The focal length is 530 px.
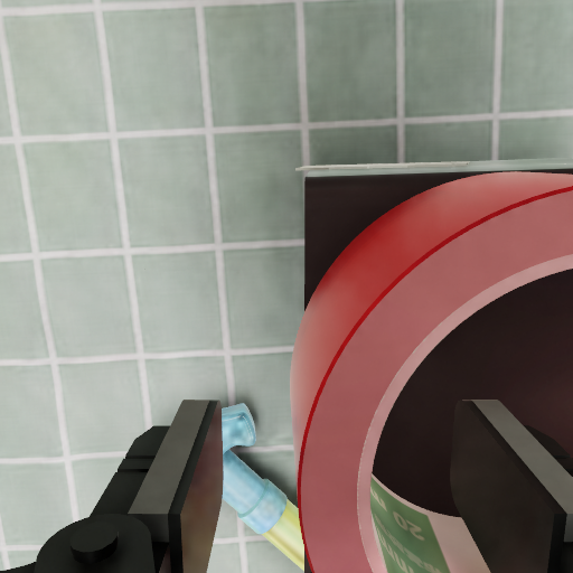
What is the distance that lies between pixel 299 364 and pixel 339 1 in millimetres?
156

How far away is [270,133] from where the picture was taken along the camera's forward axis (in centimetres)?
21.6

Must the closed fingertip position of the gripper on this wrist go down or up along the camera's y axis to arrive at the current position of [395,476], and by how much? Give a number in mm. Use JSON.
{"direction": "down", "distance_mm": 19}

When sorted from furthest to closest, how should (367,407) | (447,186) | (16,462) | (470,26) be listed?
(16,462), (470,26), (447,186), (367,407)

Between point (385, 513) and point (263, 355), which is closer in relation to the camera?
point (385, 513)

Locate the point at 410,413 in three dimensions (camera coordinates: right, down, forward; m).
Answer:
(0.032, 0.033, 0.139)

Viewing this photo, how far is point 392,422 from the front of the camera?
139mm

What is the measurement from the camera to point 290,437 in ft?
0.800

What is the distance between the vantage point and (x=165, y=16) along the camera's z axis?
206mm

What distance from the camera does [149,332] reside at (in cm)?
23.4

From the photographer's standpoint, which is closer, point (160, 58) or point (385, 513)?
point (385, 513)

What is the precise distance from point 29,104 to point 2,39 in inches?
1.00

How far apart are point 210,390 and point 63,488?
0.086 metres

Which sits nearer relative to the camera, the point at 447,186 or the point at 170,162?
the point at 447,186

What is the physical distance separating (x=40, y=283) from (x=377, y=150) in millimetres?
154

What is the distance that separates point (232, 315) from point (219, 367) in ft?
0.083

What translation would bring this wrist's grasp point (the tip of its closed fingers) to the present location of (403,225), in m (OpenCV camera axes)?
(0.014, -0.044, 0.007)

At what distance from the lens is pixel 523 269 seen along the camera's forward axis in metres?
0.084

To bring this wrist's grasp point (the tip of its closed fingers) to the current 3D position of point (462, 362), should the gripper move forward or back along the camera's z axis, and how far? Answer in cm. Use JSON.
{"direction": "forward", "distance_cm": 3.5}

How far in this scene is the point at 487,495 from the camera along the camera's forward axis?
8.7 centimetres

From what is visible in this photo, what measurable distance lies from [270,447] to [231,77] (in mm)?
162

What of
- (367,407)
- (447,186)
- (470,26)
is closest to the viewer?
(367,407)

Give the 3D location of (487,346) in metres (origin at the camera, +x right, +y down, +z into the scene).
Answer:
(0.051, 0.015, 0.135)

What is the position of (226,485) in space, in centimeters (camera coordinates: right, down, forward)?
(-2.6, 8.5, 22.6)

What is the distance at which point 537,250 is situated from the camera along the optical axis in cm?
8.3

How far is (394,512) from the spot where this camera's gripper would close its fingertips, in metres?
0.044

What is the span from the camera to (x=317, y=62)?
210 mm
